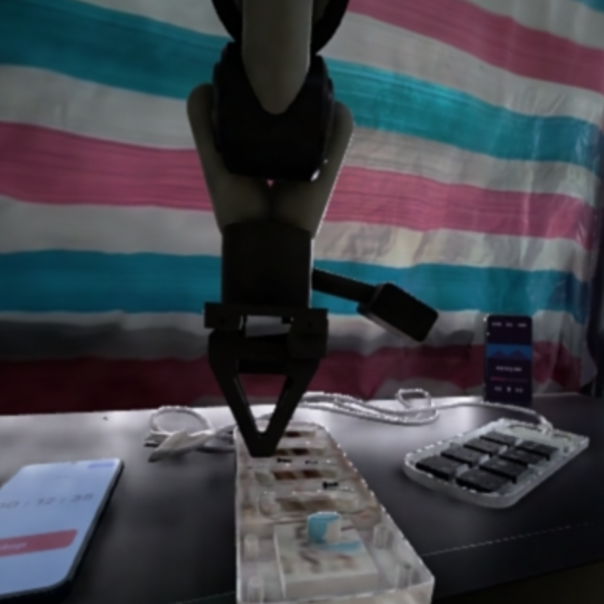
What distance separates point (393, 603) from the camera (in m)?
0.148

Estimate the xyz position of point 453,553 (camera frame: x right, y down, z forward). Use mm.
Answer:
(92, 154, 199)

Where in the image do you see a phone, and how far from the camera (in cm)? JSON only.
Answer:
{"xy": [39, 548], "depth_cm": 18.5}

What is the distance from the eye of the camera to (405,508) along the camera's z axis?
252 mm

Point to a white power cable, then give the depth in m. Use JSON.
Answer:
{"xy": [414, 422], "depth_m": 0.457}

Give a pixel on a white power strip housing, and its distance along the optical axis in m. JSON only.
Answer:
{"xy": [304, 581], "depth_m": 0.159}

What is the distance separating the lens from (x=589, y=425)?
48.5cm

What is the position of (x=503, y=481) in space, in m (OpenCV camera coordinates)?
(0.166, 0.151, 0.280)

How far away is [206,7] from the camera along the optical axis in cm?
52.2

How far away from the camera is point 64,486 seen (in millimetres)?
256

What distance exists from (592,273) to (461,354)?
0.324 meters

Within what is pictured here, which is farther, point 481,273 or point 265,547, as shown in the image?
point 481,273

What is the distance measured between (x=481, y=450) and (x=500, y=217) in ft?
1.510

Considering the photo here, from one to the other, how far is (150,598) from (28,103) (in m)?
0.503

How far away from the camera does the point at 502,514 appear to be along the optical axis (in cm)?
24.6

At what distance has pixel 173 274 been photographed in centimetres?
50.4

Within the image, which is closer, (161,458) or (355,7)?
(161,458)

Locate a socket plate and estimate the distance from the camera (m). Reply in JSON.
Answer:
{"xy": [495, 472], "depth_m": 0.304}

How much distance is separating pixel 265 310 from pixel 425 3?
0.619 m

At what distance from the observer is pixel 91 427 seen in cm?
41.6

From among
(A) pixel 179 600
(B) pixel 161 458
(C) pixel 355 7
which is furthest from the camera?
(C) pixel 355 7
